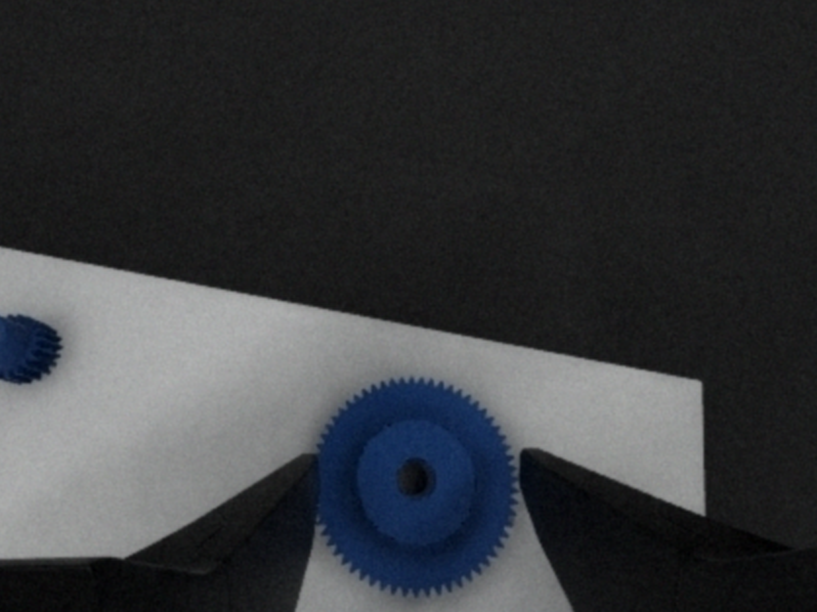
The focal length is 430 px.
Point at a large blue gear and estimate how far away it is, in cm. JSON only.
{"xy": [479, 472], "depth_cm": 12.9}
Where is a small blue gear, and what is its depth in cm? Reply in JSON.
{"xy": [8, 360], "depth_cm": 13.8}
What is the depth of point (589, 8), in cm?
21.0
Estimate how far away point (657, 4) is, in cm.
21.0
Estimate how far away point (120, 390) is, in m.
0.148
